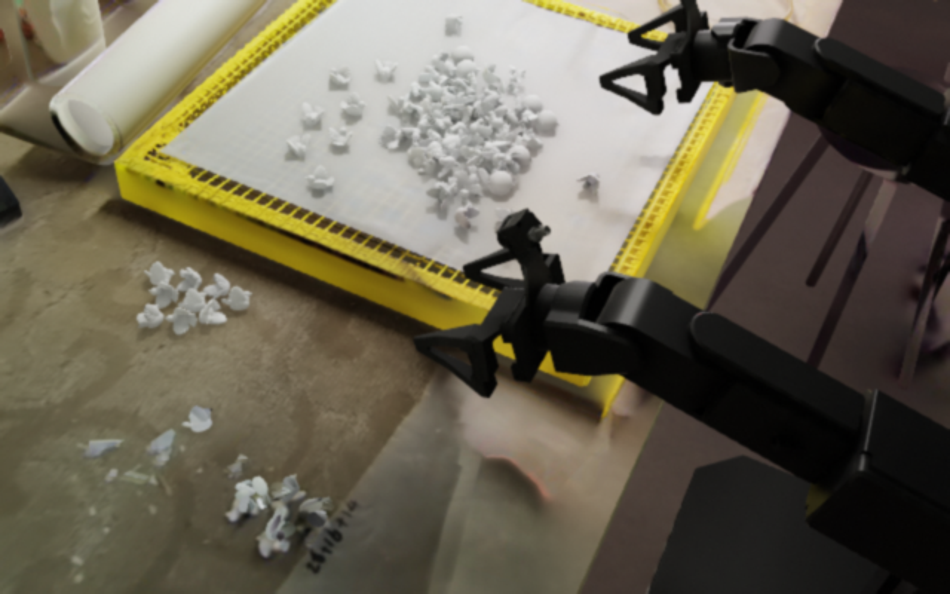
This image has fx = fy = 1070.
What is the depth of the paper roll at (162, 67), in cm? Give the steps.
Real size ~ 9.8 cm
Opposite edges: (126, 31), (183, 88)
Size in pixels = sqrt((183 - 126)**2 + (88 - 31)**2) = 81 px
Distance = focal length * real size / size in pixels = 1070 * 9.8 / 81 = 129.5 cm
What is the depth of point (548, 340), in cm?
86.8
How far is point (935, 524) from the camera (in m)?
0.79
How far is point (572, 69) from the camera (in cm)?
146.6
